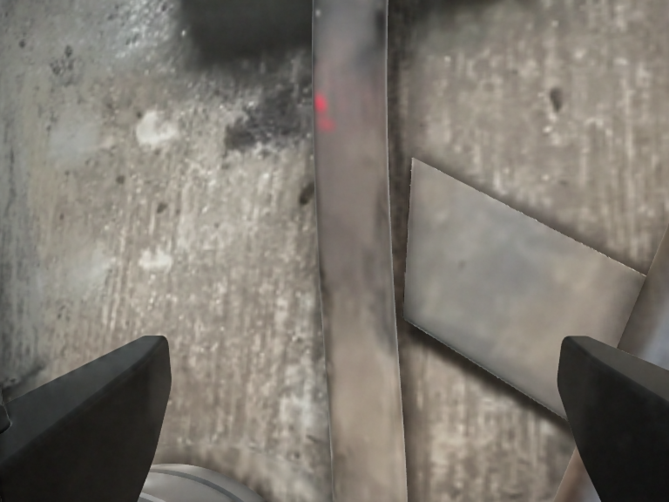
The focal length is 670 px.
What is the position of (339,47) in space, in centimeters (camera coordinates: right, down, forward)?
(0.2, -9.4, 30.8)

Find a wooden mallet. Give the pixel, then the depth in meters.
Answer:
[360, 367], 0.302 meters

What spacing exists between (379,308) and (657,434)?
0.213m

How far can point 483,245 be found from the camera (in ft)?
1.006

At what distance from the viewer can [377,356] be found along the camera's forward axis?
0.983 feet

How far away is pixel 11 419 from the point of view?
0.265ft

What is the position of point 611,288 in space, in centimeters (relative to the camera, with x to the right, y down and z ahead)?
(11.9, 1.6, 28.7)

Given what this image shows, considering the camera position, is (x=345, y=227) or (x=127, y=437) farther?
(x=345, y=227)

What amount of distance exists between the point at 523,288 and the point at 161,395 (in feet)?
0.713

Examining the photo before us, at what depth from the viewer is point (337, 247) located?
1.004 ft

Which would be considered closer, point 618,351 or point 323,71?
point 618,351

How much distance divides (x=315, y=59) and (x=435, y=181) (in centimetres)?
8.0

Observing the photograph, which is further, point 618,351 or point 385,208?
point 385,208

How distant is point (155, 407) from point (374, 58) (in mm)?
230

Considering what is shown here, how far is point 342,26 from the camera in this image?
30.8cm

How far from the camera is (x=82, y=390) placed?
9.0 cm

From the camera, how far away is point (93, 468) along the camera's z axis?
8.9 cm

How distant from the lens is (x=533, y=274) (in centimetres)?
29.8
